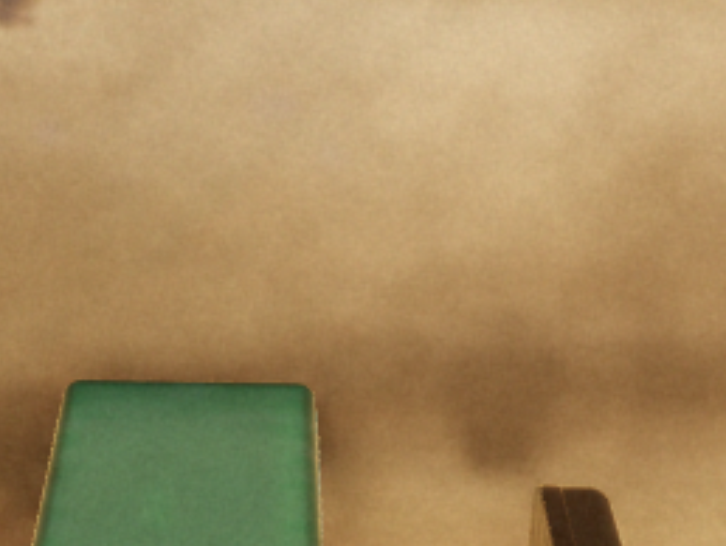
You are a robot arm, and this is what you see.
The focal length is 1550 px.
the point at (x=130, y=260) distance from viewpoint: 5.9 in
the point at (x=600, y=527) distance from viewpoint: 5.2 in
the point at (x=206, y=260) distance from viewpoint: 6.0 in
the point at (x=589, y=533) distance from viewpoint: 5.1 in
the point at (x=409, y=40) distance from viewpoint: 5.6 in
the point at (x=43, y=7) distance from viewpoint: 5.4 in
